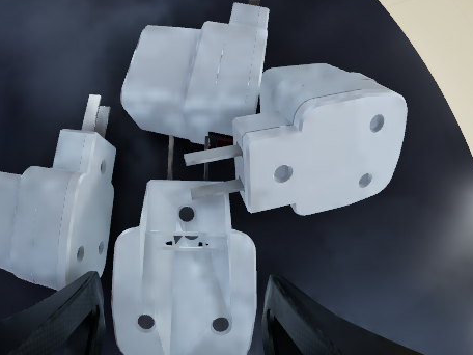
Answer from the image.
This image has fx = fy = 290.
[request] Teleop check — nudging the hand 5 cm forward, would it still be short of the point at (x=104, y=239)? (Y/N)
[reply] N
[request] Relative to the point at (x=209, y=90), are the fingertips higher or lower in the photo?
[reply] Lower
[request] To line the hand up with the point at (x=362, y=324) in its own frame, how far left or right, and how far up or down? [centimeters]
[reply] 9.3 cm to the right and 4.8 cm down
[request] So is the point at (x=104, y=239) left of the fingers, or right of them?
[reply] Left
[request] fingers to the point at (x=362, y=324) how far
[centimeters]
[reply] Approximately 10.4 cm
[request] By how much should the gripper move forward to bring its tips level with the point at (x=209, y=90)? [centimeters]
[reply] Approximately 2.4 cm
